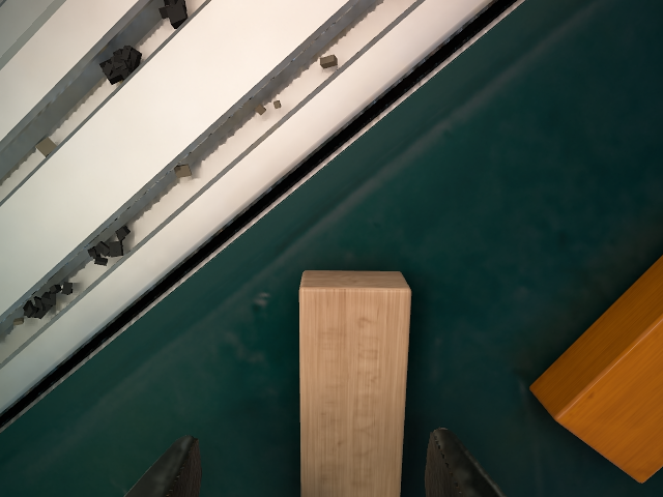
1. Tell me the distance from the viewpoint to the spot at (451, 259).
Roughly 108 mm from the viewpoint.
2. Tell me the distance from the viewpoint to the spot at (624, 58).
Roughly 97 mm from the viewpoint.
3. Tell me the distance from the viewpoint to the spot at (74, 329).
Roughly 111 mm from the viewpoint.
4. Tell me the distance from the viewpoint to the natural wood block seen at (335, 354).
Roughly 97 mm from the viewpoint.
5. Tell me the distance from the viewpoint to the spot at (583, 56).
Roughly 97 mm from the viewpoint.
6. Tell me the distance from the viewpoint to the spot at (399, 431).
Roughly 102 mm from the viewpoint.
